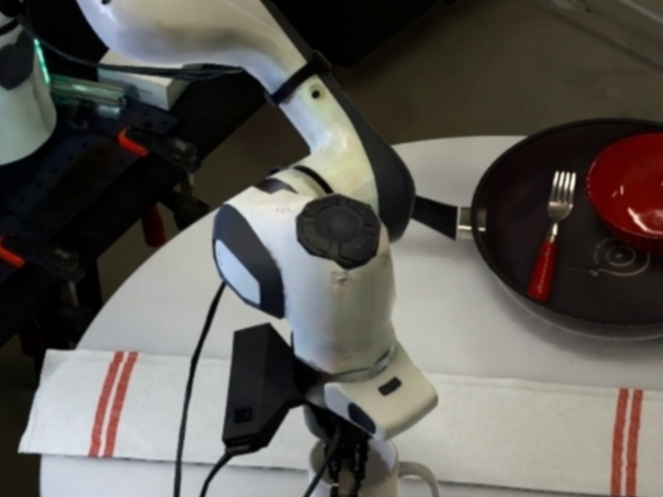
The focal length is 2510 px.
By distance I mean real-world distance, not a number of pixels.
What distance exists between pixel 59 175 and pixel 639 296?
0.635 m

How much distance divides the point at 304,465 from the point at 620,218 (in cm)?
47.0

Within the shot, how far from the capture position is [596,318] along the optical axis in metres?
2.487

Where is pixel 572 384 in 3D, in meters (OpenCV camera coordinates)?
(0.242, 0.136, 2.505)

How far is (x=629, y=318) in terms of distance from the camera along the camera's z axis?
256.2 centimetres

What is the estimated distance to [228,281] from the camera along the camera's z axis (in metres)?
2.129

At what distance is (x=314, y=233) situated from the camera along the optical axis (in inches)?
79.14

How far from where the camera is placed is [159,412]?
2.489 metres

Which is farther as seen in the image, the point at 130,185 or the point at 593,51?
the point at 593,51

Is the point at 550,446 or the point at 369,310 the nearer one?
the point at 369,310

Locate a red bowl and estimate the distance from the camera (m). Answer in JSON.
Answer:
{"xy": [654, 178], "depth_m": 2.691}

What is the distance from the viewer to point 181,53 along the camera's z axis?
2.102 m

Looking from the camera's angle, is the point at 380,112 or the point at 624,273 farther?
the point at 380,112

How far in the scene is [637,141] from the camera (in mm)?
2678

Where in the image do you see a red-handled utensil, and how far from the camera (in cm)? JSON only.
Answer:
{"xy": [561, 211], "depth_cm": 267.7}

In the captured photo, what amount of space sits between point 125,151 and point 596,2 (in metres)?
1.509

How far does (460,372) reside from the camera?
2.521 meters

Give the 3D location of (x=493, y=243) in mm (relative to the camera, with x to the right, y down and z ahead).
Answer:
(170, -5, 2633)

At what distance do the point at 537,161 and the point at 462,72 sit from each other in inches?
52.01
